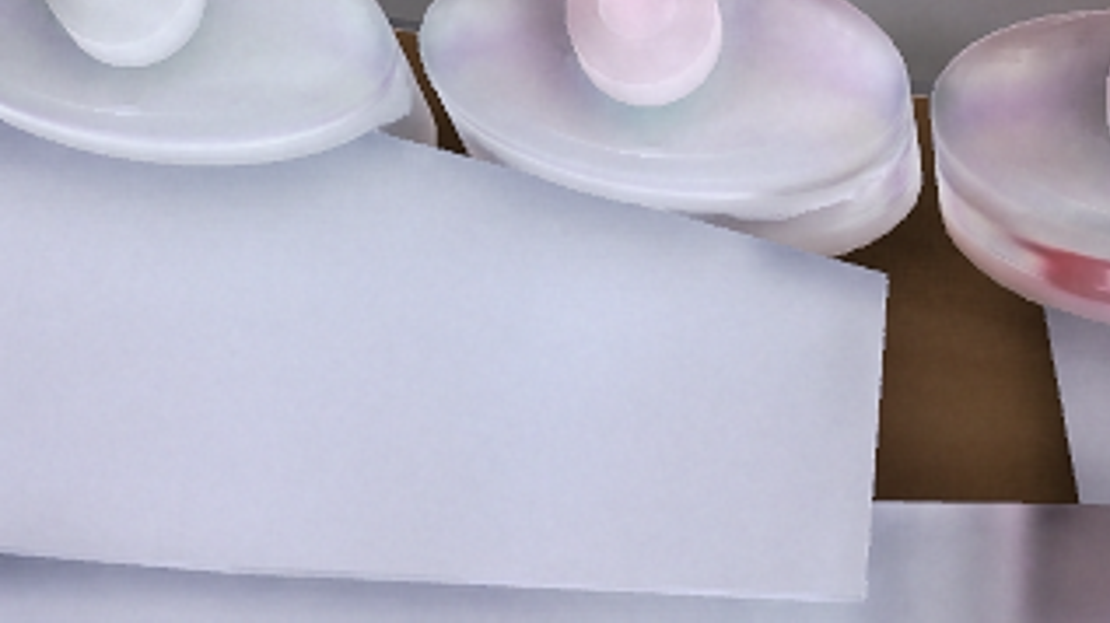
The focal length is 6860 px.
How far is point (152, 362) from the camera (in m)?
0.713
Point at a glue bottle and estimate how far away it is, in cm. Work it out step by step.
Position in the image: (768, 68)
Edges: (427, 10), (916, 141)
Size in pixels = sqrt((916 - 427)^2 + (141 - 10)^2) = 506 px
Physical size ≈ 5.3 cm
Depth = focal length * physical size / size in pixels = 6860 * 5.3 / 506 = 71.9 cm
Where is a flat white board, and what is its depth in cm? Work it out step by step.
Position in the image: (516, 449)
Edges: (426, 580), (446, 150)
Size in pixels = sqrt((446 - 426)^2 + (580 - 150)^2) = 430 px
Physical size ≈ 4.6 cm
Depth = focal length * physical size / size in pixels = 6860 * 4.6 / 430 = 73.4 cm
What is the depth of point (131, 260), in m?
0.715
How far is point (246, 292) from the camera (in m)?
0.715
